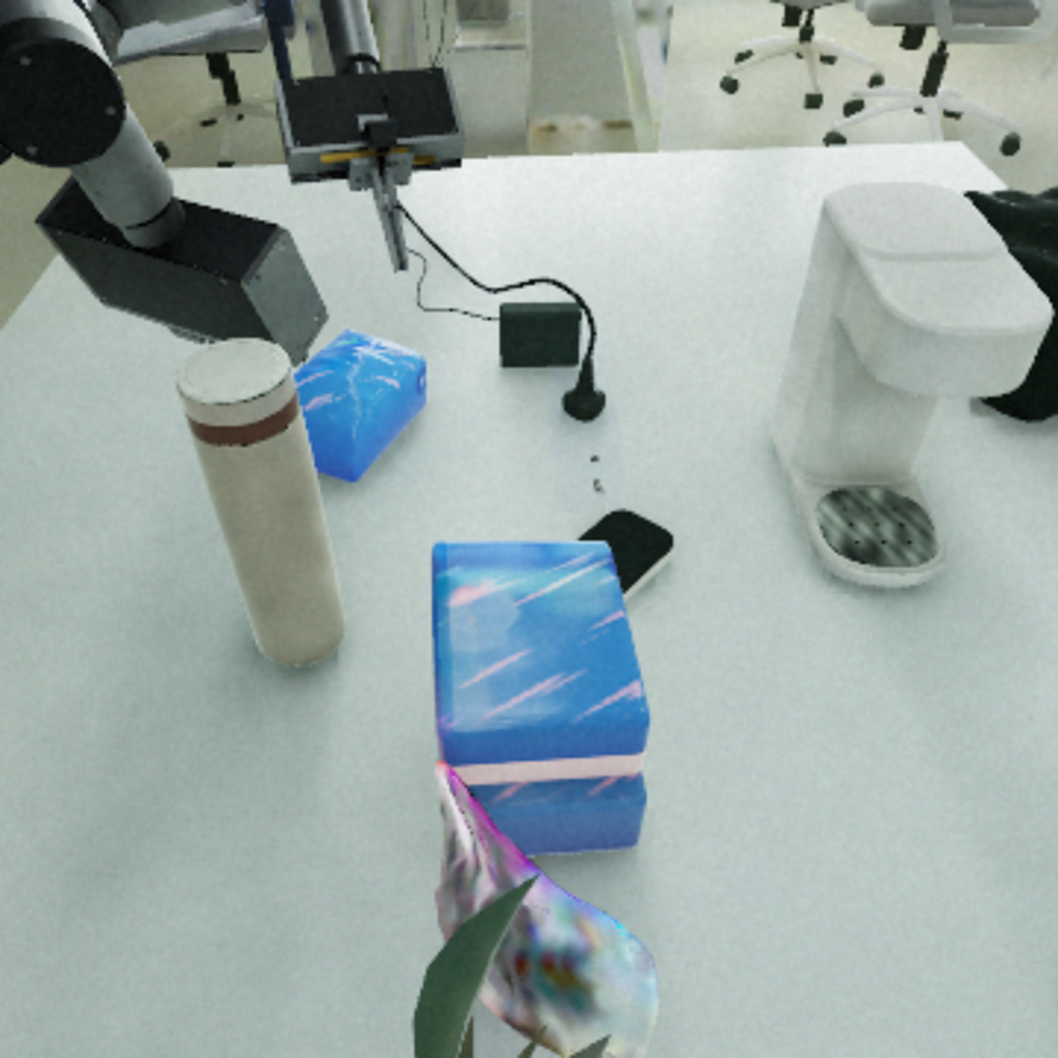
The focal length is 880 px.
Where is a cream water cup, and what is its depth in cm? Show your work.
Pixel: (301, 562)
Edge pixels: (226, 554), (328, 529)
Apparent size = sqrt((328 - 226)**2 + (554 - 529)**2) = 105 px
Real size ~ 6.2 cm
Distance from the camera = focal length * real size / apparent size = 880 * 6.2 / 105 = 52.0 cm
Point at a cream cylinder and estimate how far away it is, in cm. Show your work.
Pixel: (257, 377)
Edge pixels: (182, 406), (293, 378)
Apparent size = sqrt((293 - 182)**2 + (406 - 378)**2) = 114 px
Real size ~ 5.8 cm
Distance from the camera = focal length * real size / apparent size = 880 * 5.8 / 114 = 44.8 cm
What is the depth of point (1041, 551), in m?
0.646
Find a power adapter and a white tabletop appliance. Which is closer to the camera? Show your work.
Power adapter: at (545, 336), depth ~ 82.0 cm
White tabletop appliance: at (906, 260), depth ~ 54.9 cm
Compare the depths: 54.9 < 82.0
Closer to the camera: white tabletop appliance
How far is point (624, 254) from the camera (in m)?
1.005
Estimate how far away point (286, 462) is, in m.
0.484
